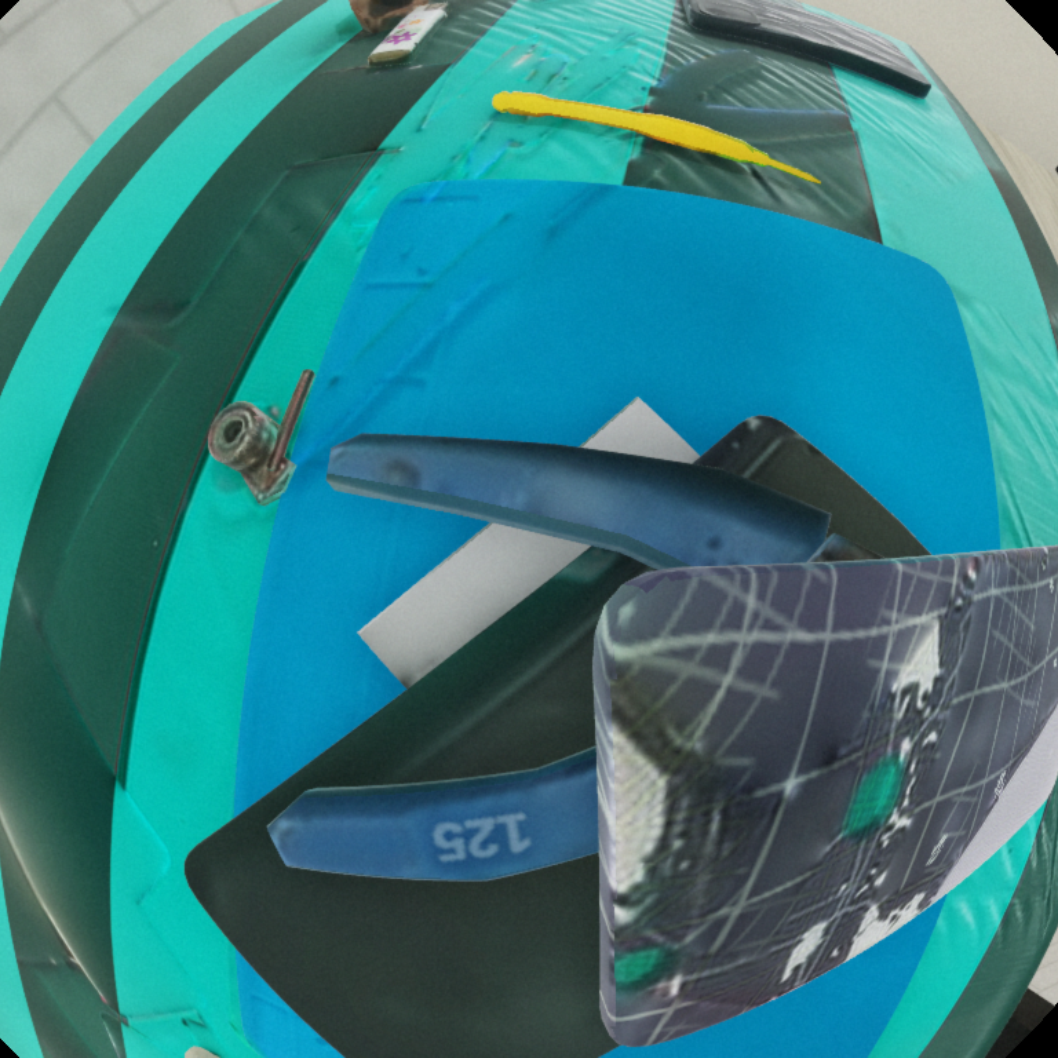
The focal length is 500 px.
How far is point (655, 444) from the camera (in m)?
0.096
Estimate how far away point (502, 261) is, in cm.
12.0
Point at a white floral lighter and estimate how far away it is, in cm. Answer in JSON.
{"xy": [415, 33], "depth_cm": 16.0}
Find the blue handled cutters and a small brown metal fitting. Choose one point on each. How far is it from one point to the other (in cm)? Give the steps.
Blue handled cutters: pixel (672, 529), depth ≈ 7.4 cm
Small brown metal fitting: pixel (256, 434), depth ≈ 10.4 cm
Gap in the image plane ≈ 8.7 cm
Depth gap = 10.4 - 7.4 = 3.0 cm
Distance = √(gap in the image plane² + depth gap²) = √(8.7² + 3.0²) = 9.2 cm
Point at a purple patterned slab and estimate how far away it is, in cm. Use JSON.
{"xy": [769, 802], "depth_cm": 4.7}
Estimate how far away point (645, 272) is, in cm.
11.6
